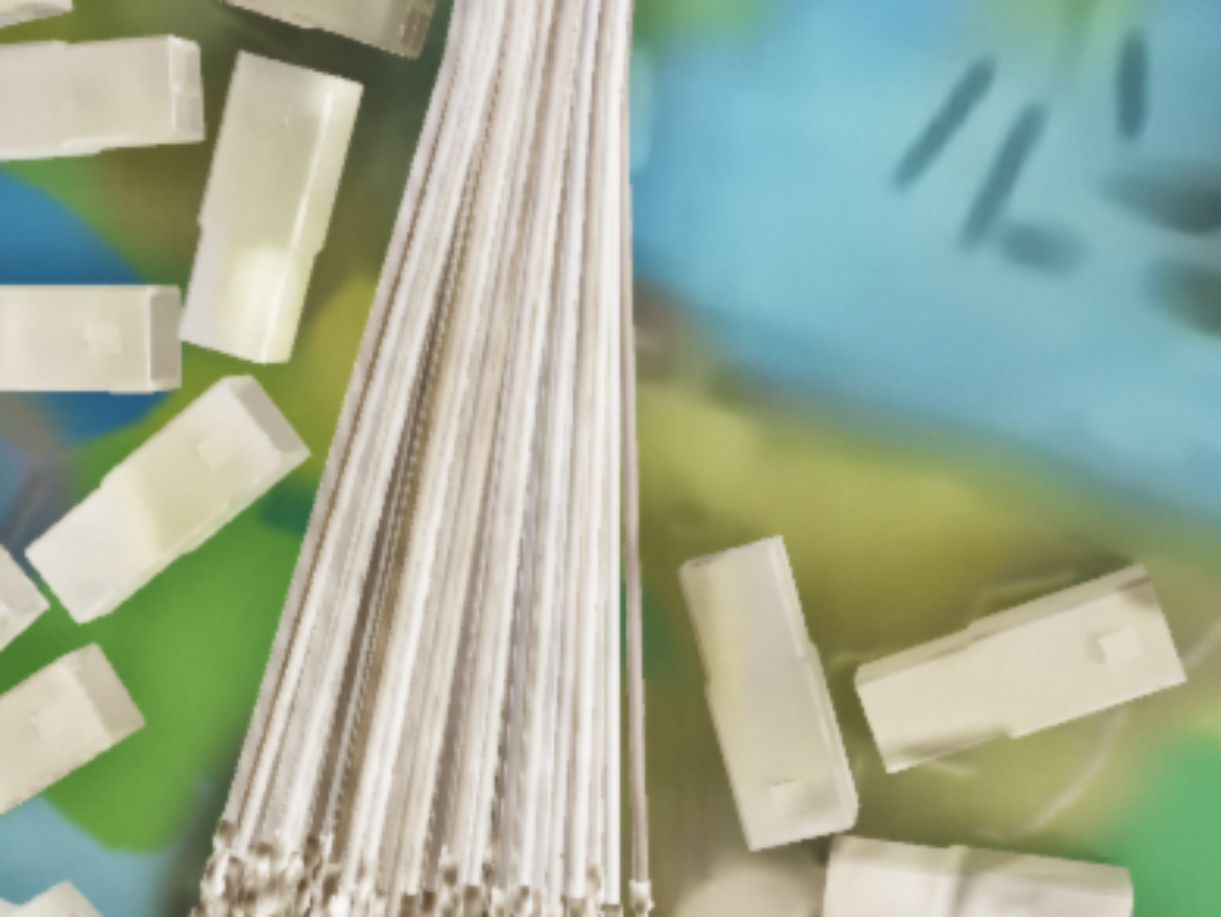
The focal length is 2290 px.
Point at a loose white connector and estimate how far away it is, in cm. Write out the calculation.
Location: (909, 693)
Edges: (867, 720), (1164, 621)
Size in pixels = sqrt((1164 - 867)^2 + (720 - 621)^2) = 313 px
Actual size ≈ 2.6 cm
Depth = focal length * actual size / size in pixels = 2290 * 2.6 / 313 = 19.0 cm
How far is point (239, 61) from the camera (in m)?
0.20
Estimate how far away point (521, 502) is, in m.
0.20
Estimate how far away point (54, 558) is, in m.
0.22
